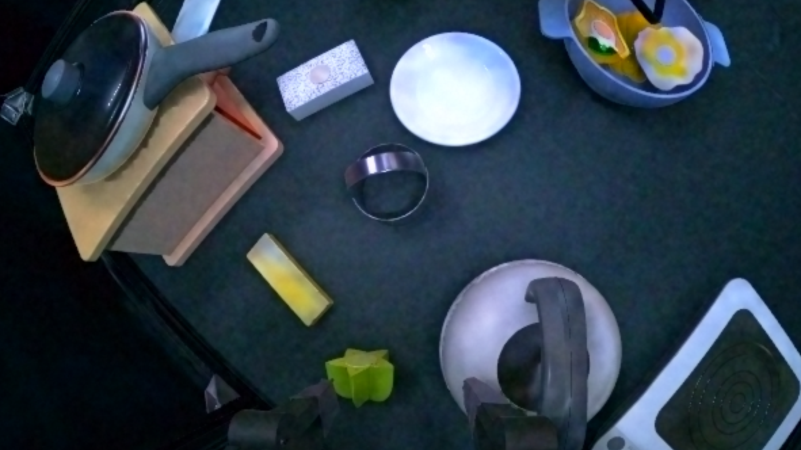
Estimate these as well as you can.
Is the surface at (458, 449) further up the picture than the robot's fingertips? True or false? False
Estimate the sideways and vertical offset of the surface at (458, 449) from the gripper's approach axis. 3.9cm to the right and 8.4cm down
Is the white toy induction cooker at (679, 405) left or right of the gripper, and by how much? 19.1cm to the right
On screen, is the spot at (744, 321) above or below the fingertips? Above
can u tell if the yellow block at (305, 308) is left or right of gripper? Left
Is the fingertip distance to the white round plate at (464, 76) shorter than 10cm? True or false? False
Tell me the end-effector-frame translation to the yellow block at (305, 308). 7.5cm to the left, 2.1cm up and 8.6cm forward
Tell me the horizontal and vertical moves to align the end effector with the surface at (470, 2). 5.4cm to the right and 27.7cm up
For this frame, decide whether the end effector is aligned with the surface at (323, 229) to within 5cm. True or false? False
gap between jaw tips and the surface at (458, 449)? ~11.1cm
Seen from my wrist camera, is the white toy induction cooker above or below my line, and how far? 3.6cm down
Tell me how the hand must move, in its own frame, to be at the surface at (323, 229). 6.5cm to the left, 7.8cm up and 10.7cm forward
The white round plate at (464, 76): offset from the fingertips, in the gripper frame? 4.4cm to the right, 19.9cm up and 11.4cm forward
